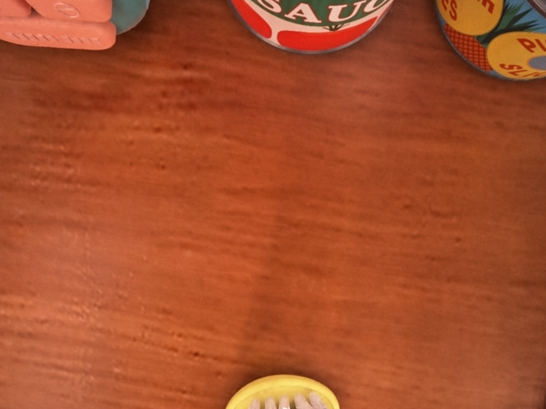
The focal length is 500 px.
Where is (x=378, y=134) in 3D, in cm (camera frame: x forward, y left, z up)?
(19.0, -4.0, 2.7)

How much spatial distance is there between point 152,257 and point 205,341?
0.126 feet

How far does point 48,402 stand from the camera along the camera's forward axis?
0.629ft

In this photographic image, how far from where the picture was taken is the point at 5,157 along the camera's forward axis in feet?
0.615

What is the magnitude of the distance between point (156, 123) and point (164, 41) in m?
0.031

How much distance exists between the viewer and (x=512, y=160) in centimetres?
19.2

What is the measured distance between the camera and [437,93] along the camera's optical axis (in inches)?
7.48

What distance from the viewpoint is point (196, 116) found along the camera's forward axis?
188 mm

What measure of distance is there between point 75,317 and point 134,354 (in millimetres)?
27

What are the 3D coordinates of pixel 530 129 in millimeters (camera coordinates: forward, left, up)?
(191, -99, 29)

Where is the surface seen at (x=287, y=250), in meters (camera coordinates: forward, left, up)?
(0.191, -0.006, -0.018)

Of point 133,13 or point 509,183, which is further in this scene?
point 509,183

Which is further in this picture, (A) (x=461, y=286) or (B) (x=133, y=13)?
(A) (x=461, y=286)

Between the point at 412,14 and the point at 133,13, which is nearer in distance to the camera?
the point at 133,13

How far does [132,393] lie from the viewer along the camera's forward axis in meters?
0.192

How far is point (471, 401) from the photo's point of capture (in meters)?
0.195

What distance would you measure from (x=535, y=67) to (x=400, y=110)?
1.85 inches

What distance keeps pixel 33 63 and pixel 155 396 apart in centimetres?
13.5

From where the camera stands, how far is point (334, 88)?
0.189m

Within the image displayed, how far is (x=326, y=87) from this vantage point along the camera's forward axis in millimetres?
189

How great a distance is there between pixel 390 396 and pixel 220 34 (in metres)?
0.154
